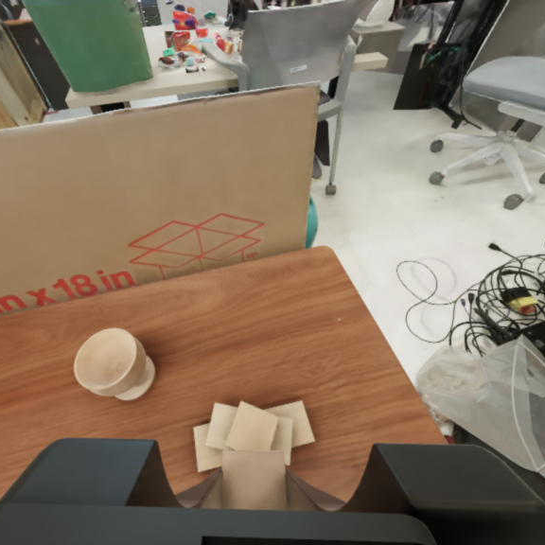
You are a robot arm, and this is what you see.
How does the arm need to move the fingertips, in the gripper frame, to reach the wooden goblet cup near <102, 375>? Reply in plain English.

The gripper-frame move from the fingertips to the wooden goblet cup near <102, 375> is 118 millimeters to the left, 0 millimeters up and 78 millimeters forward.

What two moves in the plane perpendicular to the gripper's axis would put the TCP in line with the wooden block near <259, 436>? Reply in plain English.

The sideways and vertical offset from the gripper's axis to the wooden block near <259, 436> is 7 millimeters to the right and 17 millimeters down.

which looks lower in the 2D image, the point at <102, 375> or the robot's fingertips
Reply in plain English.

The robot's fingertips are lower in the 2D image.

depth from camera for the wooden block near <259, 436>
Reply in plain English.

From where the picture was taken, the wooden block near <259, 436> is about 178 millimeters away.

